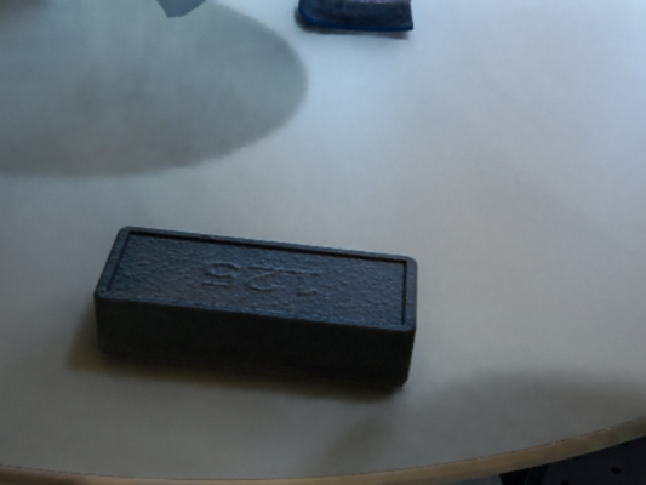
> Tell me how far into the scene the black rectangular block near (159,284) sits, measured from the camera. Measure in centimetres. Answer in JSON.
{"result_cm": 42.6}
> 70 cm: is the surface at (434,221) farther than that from the camera? Answer in JSON.
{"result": false}
> Give me the depth of the surface at (22,56). Measure in centimetres. Answer in JSON.
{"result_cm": 62.8}
> I want the depth gap: how far behind the surface at (536,320) is the surface at (200,89) in centimetres? Answer in JSON.
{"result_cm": 14.2}
> How far is the surface at (434,221) from the black rectangular block near (159,284) in centimetres? Answer in JSON.
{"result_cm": 15.6}
> How far into the scene is the surface at (612,96), counting from the camera in centimetres? Answer in JSON.
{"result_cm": 64.0}
